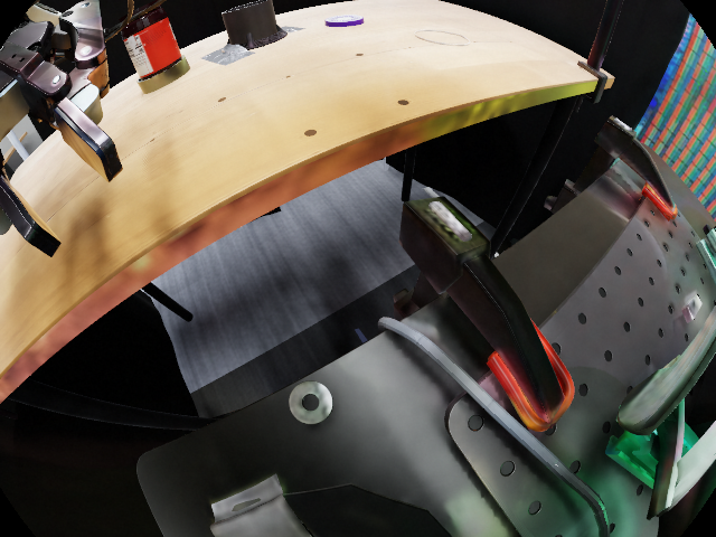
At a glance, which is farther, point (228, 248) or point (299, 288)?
point (228, 248)

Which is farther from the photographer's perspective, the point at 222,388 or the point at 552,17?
the point at 222,388

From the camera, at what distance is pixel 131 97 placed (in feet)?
0.96

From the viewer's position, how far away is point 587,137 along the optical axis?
0.57 meters

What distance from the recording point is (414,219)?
107mm

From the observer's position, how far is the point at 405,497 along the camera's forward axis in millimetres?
94

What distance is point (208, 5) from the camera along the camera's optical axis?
1.550ft

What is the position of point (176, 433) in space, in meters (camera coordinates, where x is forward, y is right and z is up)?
(0.648, -0.545, -0.495)

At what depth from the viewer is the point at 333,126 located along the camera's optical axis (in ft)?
0.61

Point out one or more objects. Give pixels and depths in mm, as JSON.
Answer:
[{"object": "black holder", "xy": [250, 30], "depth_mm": 297}, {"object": "steel washer", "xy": [302, 389], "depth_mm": 117}, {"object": "tape roll", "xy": [172, 72], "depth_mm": 278}]

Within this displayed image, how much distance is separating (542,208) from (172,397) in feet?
4.70

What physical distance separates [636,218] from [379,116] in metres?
0.21

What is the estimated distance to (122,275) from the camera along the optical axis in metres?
0.14

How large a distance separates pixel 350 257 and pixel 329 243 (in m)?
0.12

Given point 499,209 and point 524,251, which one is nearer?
point 524,251

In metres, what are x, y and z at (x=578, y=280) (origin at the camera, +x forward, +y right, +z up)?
(0.139, 0.133, -0.007)

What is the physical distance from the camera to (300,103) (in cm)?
20.7

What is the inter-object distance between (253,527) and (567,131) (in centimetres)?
97.5
